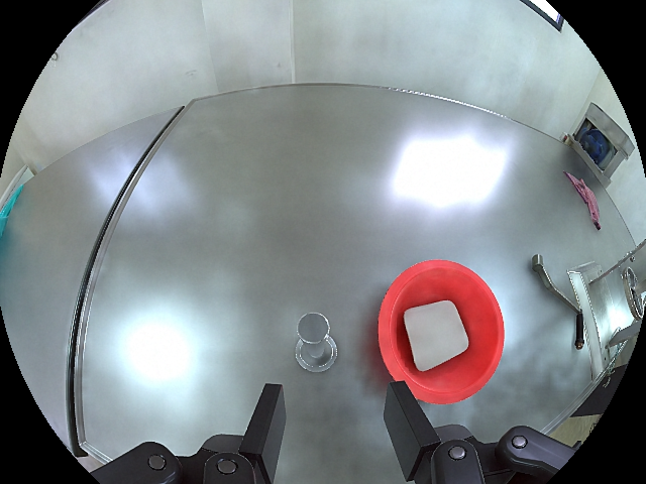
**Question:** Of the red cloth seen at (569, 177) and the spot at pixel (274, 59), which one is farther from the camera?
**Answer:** The spot at pixel (274, 59) lies farther out.

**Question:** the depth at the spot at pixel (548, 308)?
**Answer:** Close to 26.9 cm.

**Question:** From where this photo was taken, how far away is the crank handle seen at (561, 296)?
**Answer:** I'd estimate 26.3 cm.

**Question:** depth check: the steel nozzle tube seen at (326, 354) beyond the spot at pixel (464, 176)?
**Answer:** no

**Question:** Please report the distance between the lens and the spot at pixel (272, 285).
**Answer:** Roughly 30.1 cm from the viewpoint.

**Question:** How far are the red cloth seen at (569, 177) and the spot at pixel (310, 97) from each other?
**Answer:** Close to 112.5 cm.

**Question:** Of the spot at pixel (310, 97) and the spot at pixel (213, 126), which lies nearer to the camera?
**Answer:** Should be the spot at pixel (213, 126).

